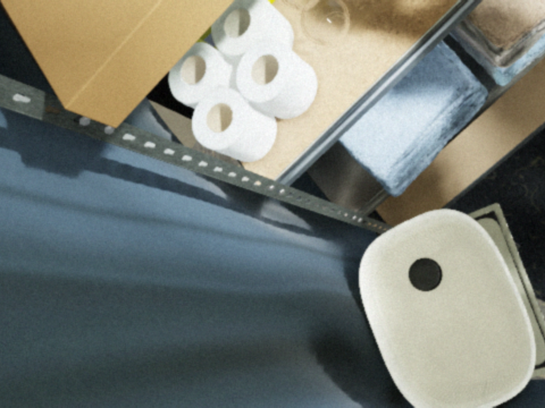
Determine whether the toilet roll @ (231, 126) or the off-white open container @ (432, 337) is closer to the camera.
The toilet roll.
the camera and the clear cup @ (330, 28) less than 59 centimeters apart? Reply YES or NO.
NO.
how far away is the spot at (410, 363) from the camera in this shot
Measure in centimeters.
136.3 centimeters.
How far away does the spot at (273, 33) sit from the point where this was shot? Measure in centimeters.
101.9 centimeters.
